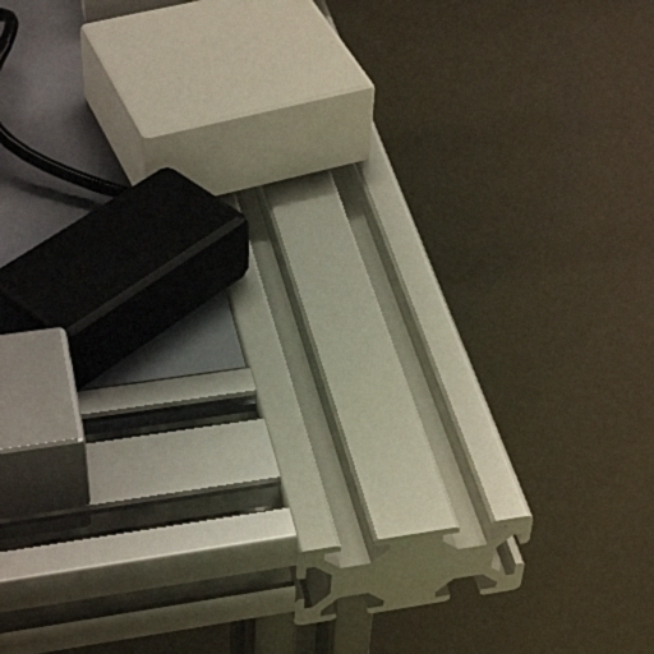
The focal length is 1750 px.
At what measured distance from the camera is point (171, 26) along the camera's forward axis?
52.7 centimetres

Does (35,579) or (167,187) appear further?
(167,187)

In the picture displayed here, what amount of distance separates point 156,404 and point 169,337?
1.16 inches

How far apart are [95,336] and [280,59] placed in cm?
11.7

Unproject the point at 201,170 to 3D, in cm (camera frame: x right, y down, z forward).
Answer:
(-3.6, -4.5, 50.4)

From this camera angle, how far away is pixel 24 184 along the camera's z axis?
51.5 centimetres

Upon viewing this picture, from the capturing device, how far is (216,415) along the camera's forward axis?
456 millimetres

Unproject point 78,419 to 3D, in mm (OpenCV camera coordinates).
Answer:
(-59, 22, 413)

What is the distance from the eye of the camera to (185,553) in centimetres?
41.4

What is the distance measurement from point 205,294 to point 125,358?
0.03 metres

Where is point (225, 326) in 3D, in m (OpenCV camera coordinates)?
(-0.028, 0.000, 0.476)

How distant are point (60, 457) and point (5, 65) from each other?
19.0 centimetres

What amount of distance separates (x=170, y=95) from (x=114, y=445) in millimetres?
116

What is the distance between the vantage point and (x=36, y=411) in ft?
1.36

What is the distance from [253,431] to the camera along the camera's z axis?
17.43 inches

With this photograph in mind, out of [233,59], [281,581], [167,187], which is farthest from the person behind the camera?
[233,59]

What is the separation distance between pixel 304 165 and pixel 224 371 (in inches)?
3.45

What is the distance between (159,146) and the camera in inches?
19.34

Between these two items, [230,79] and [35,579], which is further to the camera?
[230,79]

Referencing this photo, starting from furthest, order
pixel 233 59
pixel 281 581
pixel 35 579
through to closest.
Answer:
1. pixel 233 59
2. pixel 281 581
3. pixel 35 579

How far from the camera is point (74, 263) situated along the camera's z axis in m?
0.46

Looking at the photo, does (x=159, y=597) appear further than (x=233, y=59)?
No

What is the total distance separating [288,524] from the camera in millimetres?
422
